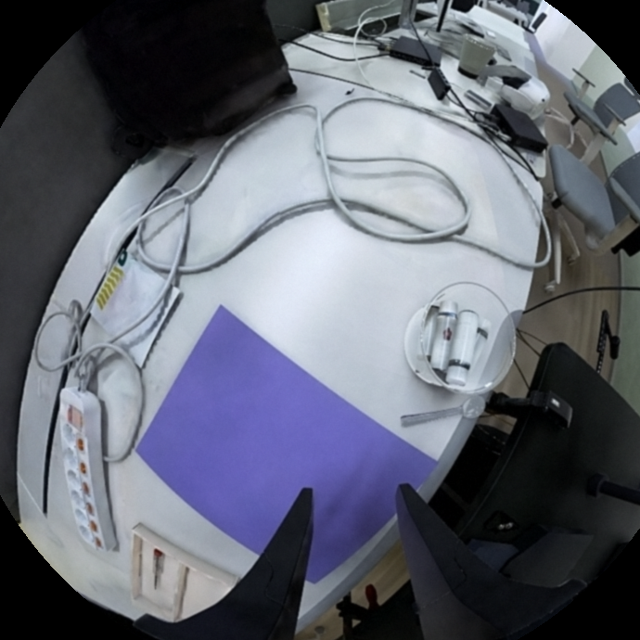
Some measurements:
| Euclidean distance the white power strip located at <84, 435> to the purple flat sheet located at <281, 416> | 0.299 m |
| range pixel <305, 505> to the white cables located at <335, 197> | 0.318 m |
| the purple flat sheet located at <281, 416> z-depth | 0.285 m |
